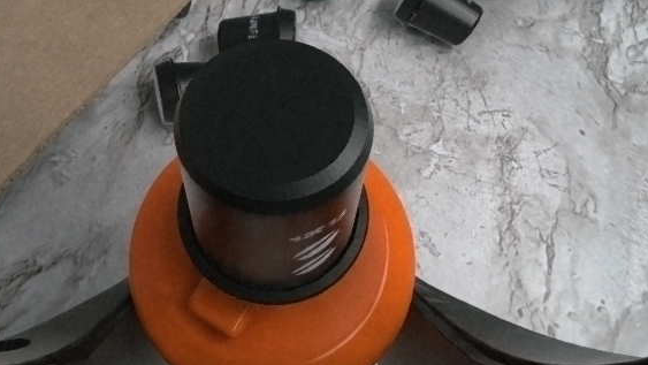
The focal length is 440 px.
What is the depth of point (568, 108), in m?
0.252
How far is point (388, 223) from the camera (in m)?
0.097
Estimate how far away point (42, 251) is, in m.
0.210
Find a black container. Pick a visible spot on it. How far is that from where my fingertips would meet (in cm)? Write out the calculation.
Where the fingertips would meet: pixel (271, 246), depth ≈ 14.2 cm
Black container: pixel (254, 127), depth ≈ 5.3 cm
Forward = object depth − fingertip depth = 5.3 − 14.2 = -8.9 cm
Right of the fingertips ≈ -0.4 cm
Down from the fingertips ≈ -3.6 cm
Total distance = √(forward² + right² + down²) = √((-8.9)² + (-0.4)² + (-3.6)²) = 9.6 cm
